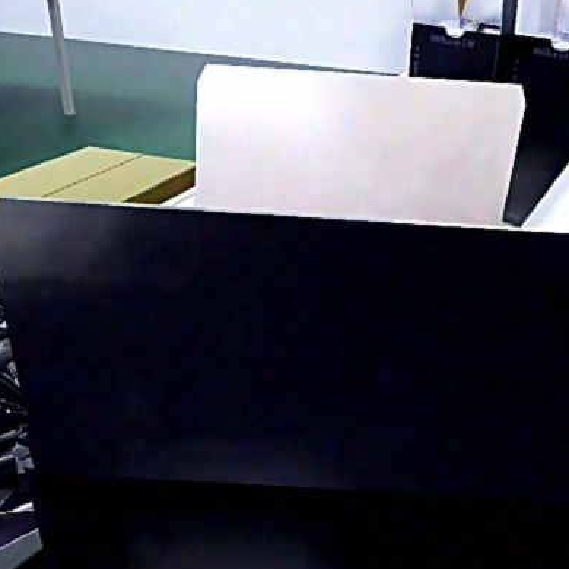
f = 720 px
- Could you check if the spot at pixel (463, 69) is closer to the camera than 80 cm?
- Yes.
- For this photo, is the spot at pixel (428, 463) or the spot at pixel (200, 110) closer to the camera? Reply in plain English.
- The spot at pixel (428, 463), by the look of it.
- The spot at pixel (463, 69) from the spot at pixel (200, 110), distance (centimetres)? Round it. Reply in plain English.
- About 39 cm.
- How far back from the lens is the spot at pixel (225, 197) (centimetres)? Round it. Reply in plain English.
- The spot at pixel (225, 197) sits about 13 cm away.
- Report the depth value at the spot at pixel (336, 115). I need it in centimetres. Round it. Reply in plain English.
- Maybe 12 cm.
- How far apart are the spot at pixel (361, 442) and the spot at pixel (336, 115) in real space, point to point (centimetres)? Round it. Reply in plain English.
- ~7 cm
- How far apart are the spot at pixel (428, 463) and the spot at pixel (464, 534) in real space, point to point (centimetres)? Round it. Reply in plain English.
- Roughly 1 cm in a straight line.
